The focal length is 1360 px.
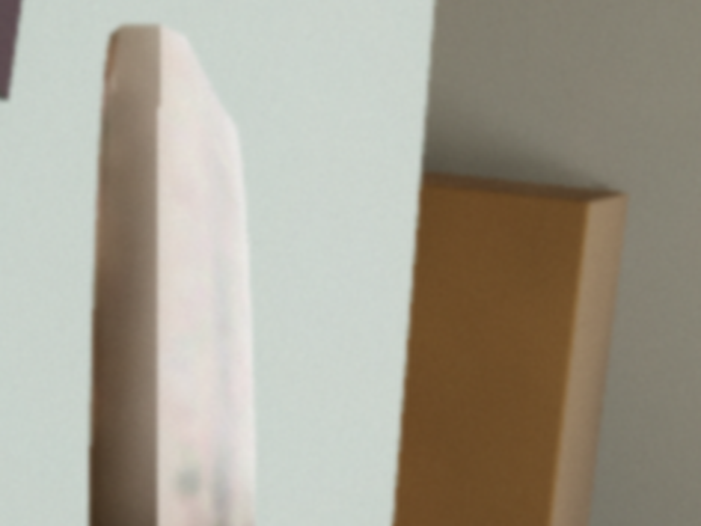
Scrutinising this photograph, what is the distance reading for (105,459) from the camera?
0.114m

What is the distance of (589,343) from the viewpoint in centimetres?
195.8

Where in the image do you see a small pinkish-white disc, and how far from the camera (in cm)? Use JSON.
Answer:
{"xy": [161, 167], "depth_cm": 12.7}

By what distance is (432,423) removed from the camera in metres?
1.833

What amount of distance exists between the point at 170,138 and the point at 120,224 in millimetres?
12

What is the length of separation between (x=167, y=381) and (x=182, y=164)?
0.023 m

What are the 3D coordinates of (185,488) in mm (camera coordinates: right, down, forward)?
(-14, 19, 116)

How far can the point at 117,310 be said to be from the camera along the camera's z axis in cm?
11.8

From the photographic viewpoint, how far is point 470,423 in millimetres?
1818

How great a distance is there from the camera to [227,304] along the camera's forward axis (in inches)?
5.06

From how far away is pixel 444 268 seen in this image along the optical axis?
181.3cm

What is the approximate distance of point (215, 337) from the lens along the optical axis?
0.124 m

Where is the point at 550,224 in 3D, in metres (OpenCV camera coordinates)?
(0.249, -0.049, 1.771)
